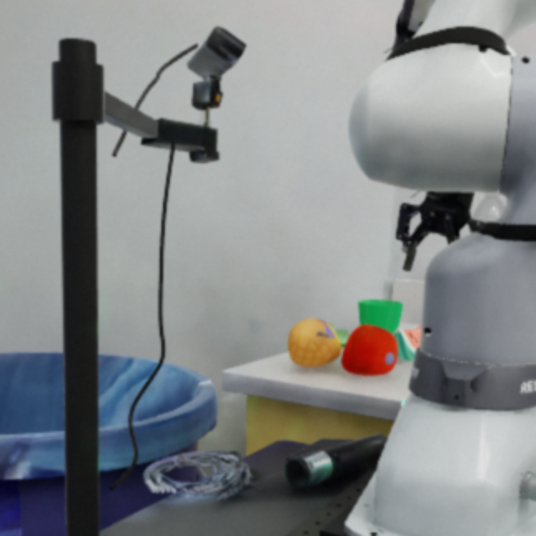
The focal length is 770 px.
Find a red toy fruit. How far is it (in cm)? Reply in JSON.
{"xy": [367, 352], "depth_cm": 111.6}
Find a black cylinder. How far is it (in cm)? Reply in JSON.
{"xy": [323, 470], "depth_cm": 86.5}
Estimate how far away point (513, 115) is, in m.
0.59
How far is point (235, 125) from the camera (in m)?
1.53
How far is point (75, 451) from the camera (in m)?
0.68
